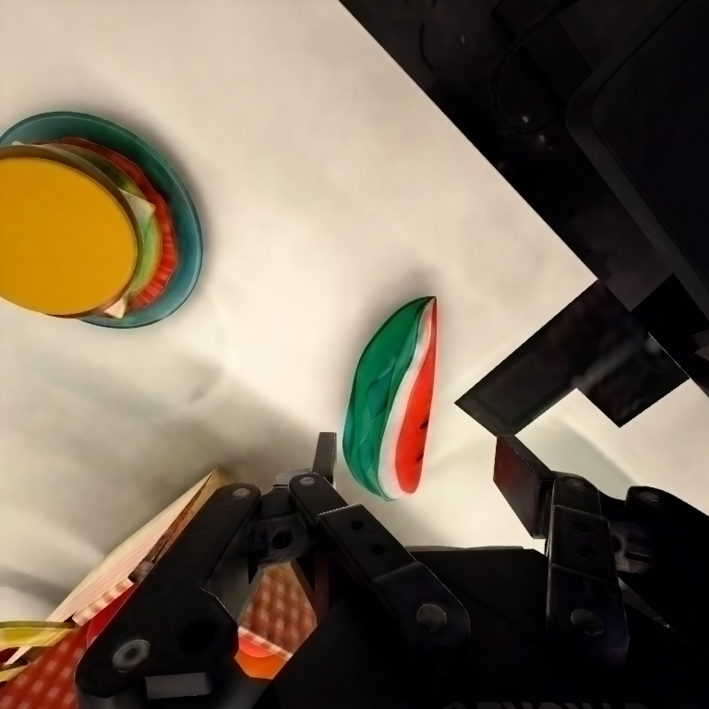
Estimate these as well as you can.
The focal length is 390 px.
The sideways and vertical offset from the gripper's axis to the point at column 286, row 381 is 6.6 cm left and 0.9 cm up.
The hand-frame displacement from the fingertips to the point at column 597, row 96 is 8.4 cm right, 15.1 cm up and 3.9 cm forward.
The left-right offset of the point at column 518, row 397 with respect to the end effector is 7.8 cm right.
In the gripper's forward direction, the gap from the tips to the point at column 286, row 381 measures 7.4 cm.
